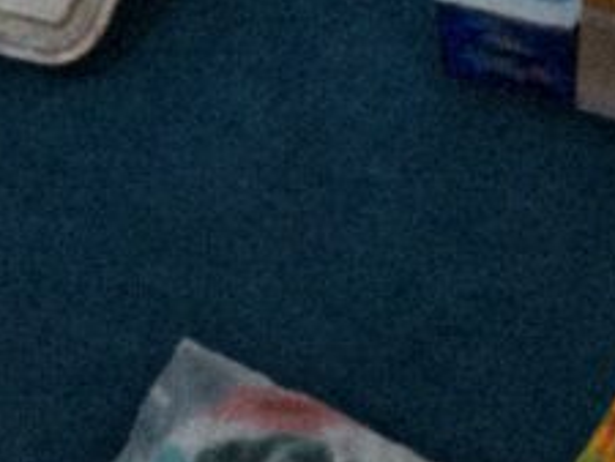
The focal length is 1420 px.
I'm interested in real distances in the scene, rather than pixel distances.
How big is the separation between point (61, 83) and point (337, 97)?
11.4 cm

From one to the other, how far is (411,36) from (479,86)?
0.039 m

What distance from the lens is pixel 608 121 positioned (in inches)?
21.15

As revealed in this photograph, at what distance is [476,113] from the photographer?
1.793 ft

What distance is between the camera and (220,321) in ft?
1.632

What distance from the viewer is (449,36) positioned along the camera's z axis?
541mm

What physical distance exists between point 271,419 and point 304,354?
0.052m

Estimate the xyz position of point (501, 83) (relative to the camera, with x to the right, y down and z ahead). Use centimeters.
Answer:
(7.5, -5.7, 54.9)

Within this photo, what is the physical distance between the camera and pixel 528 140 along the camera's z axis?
0.535m

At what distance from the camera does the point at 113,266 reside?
0.518 metres

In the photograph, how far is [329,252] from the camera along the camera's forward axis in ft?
1.679

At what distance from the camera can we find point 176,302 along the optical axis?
1.656ft

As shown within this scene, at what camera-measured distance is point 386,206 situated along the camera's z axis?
522 mm

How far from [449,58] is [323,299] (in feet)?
0.378

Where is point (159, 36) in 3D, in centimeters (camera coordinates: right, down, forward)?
(-6.1, -8.1, 59.2)

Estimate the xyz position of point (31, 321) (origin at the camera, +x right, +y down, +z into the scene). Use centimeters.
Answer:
(-9.9, 3.2, 50.6)
